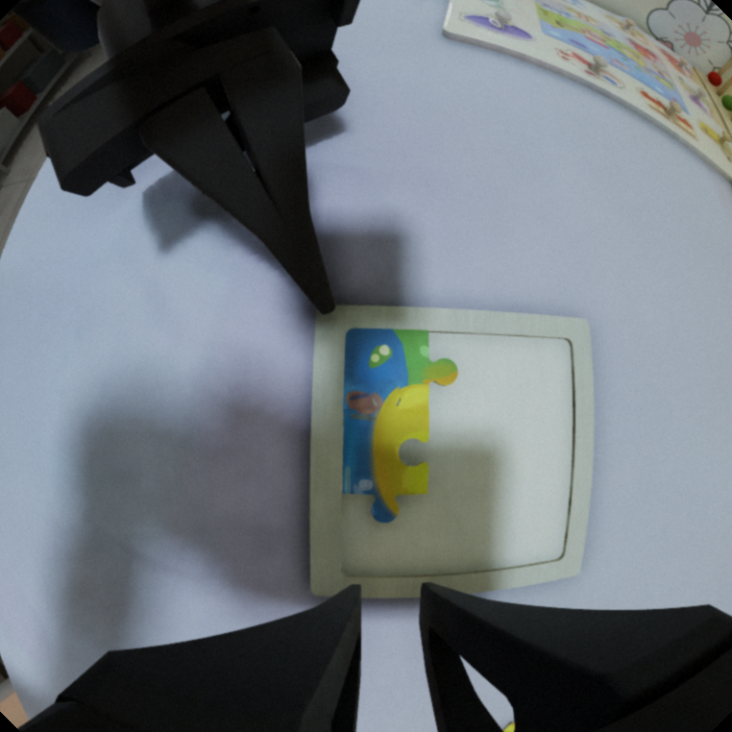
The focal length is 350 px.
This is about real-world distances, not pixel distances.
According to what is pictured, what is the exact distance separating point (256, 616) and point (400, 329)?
0.129m

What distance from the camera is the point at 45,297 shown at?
12.8 cm

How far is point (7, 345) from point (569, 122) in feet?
1.149

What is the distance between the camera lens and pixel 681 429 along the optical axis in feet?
0.394

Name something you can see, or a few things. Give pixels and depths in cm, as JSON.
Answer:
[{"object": "duck puzzle board", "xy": [528, 396], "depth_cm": 11.9}]

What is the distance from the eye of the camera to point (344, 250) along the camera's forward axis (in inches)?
5.06

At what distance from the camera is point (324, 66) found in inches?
3.92

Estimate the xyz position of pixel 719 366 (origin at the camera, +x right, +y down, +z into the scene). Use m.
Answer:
(0.201, 0.000, 0.124)

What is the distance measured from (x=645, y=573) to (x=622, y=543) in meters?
0.033

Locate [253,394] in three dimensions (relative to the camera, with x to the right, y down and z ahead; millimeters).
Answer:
(-41, 10, 122)

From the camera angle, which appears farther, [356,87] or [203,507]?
[356,87]

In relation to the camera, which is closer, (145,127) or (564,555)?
(145,127)

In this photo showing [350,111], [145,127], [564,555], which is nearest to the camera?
[145,127]

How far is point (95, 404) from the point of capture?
0.121 metres

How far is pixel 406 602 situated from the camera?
4.45 inches

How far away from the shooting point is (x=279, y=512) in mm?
117

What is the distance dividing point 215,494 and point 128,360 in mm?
68

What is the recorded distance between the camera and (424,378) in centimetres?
11.8
